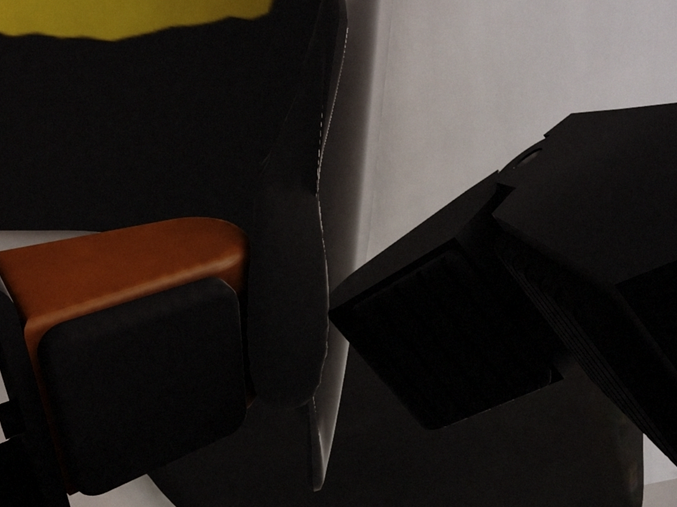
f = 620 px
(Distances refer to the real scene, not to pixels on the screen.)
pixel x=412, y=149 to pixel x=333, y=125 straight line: 148 mm
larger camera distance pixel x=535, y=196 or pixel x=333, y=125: Pixel x=333, y=125
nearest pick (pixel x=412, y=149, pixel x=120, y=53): Pixel x=120, y=53
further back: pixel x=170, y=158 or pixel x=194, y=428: Pixel x=170, y=158
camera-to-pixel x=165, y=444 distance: 73 mm
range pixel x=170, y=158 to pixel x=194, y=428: 170 mm
